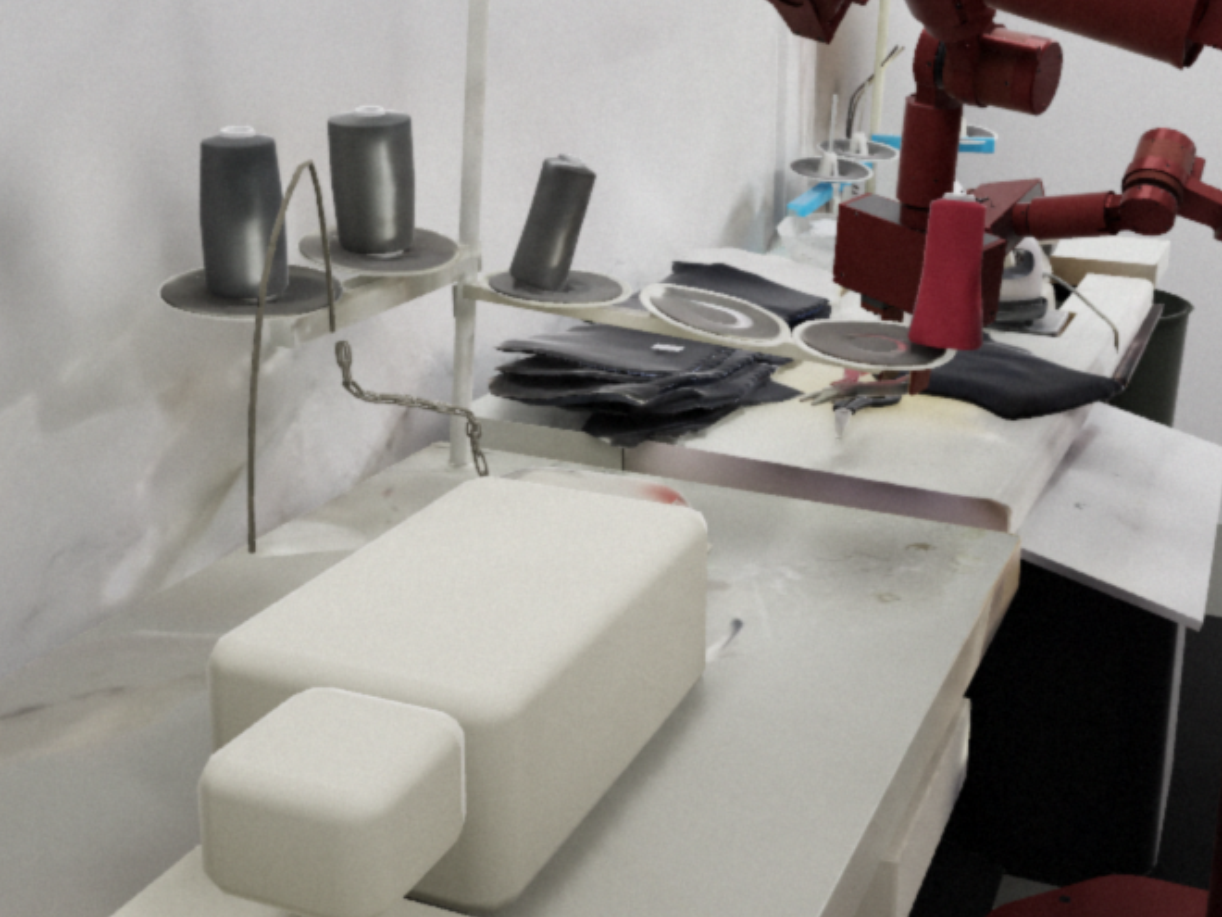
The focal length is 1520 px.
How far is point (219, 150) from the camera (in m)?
0.993
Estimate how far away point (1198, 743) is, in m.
2.398
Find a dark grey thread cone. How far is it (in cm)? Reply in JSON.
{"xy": [547, 239], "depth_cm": 119.2}
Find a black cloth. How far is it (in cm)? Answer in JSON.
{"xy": [1010, 391], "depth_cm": 147.7}
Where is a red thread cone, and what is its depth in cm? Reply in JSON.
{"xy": [954, 314], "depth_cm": 110.1}
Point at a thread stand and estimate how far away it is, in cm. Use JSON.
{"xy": [689, 314], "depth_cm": 116.3}
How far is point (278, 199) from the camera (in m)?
1.022
